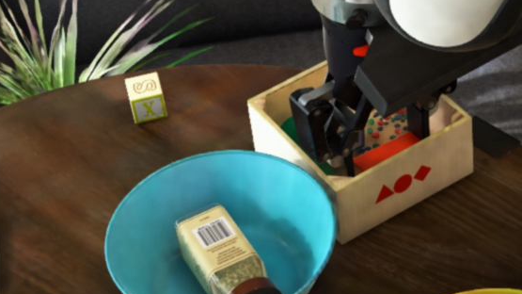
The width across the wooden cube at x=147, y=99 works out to 0.1 ft.
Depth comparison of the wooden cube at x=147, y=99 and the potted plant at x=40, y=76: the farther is the potted plant.
